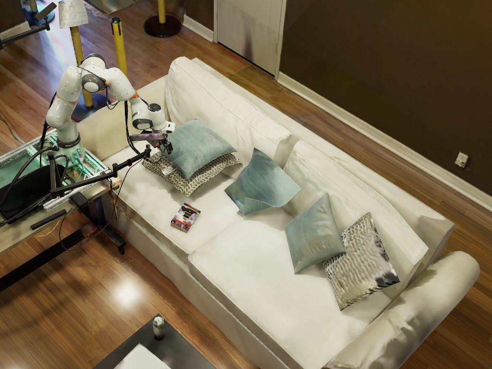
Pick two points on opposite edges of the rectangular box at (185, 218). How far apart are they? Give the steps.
True span ≈ 11.5 cm
Endpoints: (177, 212), (193, 223)
Span in the image = √((193 - 177)² + (223 - 212)²) = 19 px
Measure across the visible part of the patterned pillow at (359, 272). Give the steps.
True span ≈ 38.1 cm
Endpoints: (342, 232), (369, 295)
Span in the image = √((369 - 342)² + (295 - 232)²) = 69 px
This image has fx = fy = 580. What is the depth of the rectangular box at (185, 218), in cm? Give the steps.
Depth = focal length × true span / span in the image = 580 × 11.5 / 19 = 351.1 cm
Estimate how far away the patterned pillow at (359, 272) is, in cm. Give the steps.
Depth = focal length × true span / span in the image = 580 × 38.1 / 69 = 320.3 cm
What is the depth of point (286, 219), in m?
3.485
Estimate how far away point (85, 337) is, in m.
3.422
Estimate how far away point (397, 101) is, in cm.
432.2
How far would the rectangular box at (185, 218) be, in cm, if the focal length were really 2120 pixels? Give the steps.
Depth = focal length × true span / span in the image = 2120 × 11.5 / 19 = 1283.2 cm
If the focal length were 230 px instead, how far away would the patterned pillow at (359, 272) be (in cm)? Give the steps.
Depth = focal length × true span / span in the image = 230 × 38.1 / 69 = 127.0 cm
